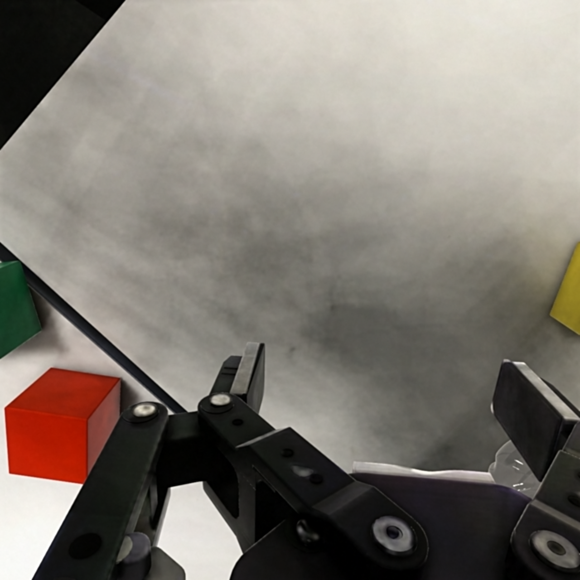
**Distance from camera: which is greater, point (103,24) or point (481,185)?**
Point (103,24), it's more distant.

**please estimate depth for point (25,555)
Measure in metres.**
It's about 0.353 metres away.

**checking depth order, point (95,106) or point (533,374) nearer the camera?**
It looks like point (533,374) is nearer.

**Give me the range from the camera to point (115,2). Measure in metres.**
That's 0.683 metres.

**Find the depth of point (128,201). Measure in metres.**
Roughly 0.258 metres from the viewpoint.

